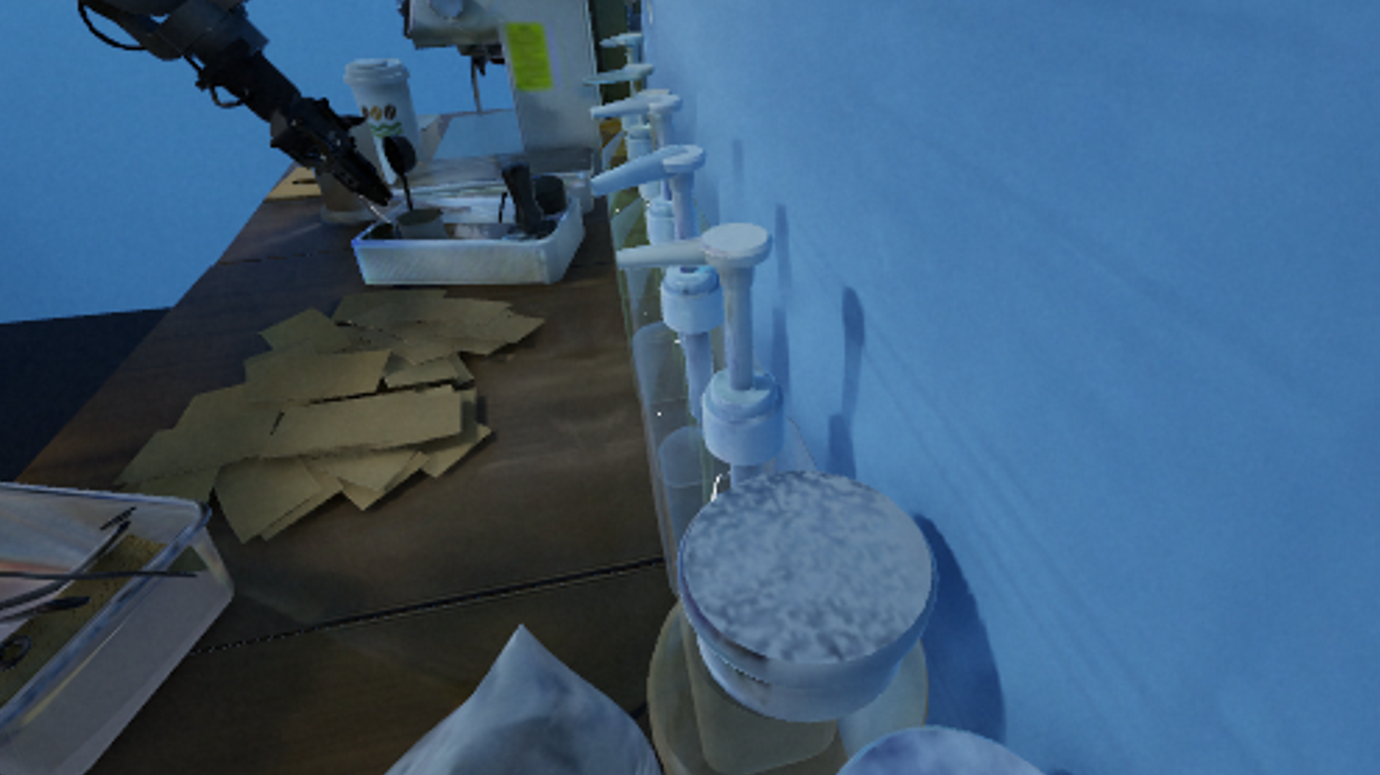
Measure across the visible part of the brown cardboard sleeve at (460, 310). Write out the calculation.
Physical span ≈ 11.8 cm
Opposite edges: (398, 307), (501, 313)
Apparent span = √((501 - 398)² + (313 - 307)²) = 103 px
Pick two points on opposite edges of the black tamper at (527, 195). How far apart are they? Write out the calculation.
Physical span ≈ 8.9 cm
Opposite edges: (523, 162), (533, 239)
Apparent span = √((533 - 523)² + (239 - 162)²) = 78 px
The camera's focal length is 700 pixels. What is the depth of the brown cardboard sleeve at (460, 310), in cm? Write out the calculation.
Depth = focal length × physical span / apparent span = 700 × 11.8 / 103 = 80.2 cm
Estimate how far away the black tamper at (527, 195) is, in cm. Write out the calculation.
Depth = focal length × physical span / apparent span = 700 × 8.9 / 78 = 79.9 cm
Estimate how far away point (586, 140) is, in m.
1.072
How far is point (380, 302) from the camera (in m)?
0.813
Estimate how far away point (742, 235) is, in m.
0.261
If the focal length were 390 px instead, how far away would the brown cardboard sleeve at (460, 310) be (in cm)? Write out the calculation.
Depth = focal length × physical span / apparent span = 390 × 11.8 / 103 = 44.7 cm
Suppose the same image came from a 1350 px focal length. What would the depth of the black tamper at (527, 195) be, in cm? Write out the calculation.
Depth = focal length × physical span / apparent span = 1350 × 8.9 / 78 = 154.0 cm
